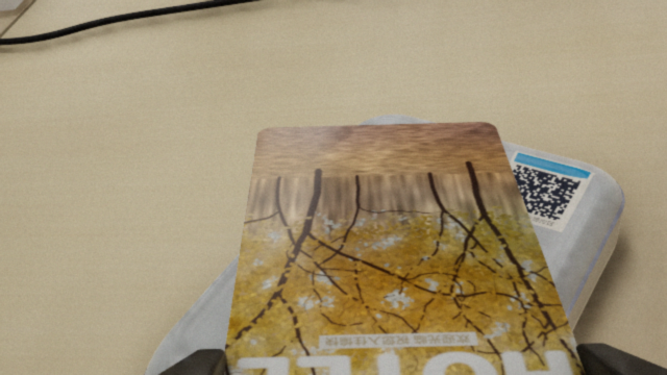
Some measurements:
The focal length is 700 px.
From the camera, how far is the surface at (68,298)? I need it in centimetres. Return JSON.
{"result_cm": 23.4}
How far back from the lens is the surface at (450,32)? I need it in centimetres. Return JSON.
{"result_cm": 32.1}
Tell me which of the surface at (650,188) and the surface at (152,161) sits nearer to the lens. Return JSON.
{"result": "surface at (650,188)"}
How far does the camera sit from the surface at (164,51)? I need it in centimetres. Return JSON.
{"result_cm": 35.5}
